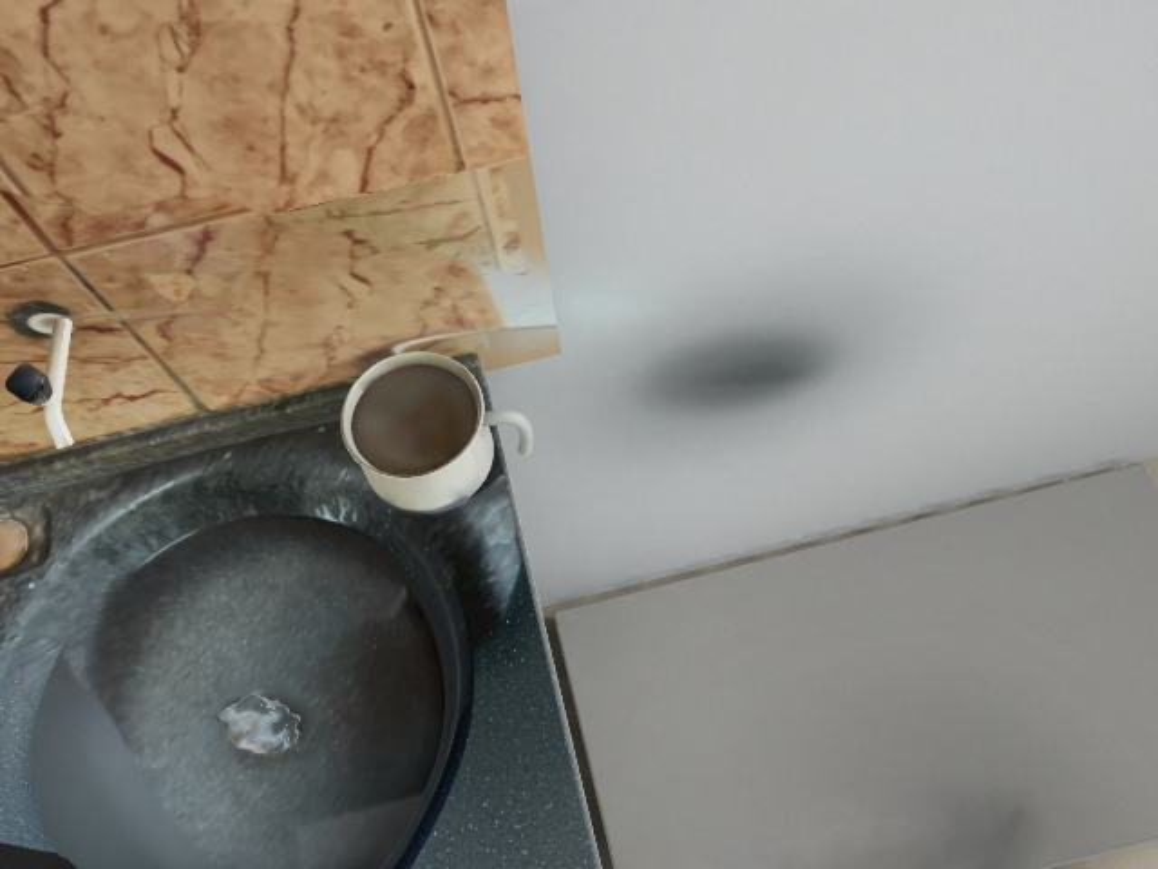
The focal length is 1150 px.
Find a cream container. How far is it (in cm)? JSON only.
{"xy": [411, 401], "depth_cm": 115.0}
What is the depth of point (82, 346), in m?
1.055
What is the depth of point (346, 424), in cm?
113.3
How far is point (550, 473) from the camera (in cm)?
155.7
